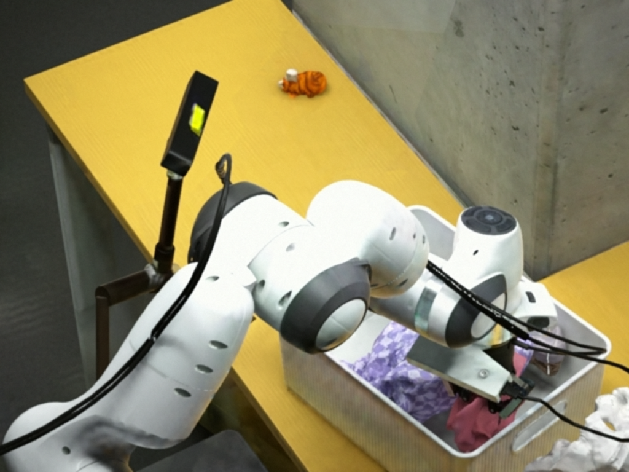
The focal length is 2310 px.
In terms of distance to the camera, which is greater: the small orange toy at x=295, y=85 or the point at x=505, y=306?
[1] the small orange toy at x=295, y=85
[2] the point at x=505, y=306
[1] the small orange toy at x=295, y=85
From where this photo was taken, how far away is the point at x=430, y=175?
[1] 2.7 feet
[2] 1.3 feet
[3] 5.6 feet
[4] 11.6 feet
[4] 11.6 feet
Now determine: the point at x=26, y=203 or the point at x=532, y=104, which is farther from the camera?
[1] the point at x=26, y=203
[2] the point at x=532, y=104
[1] the point at x=26, y=203
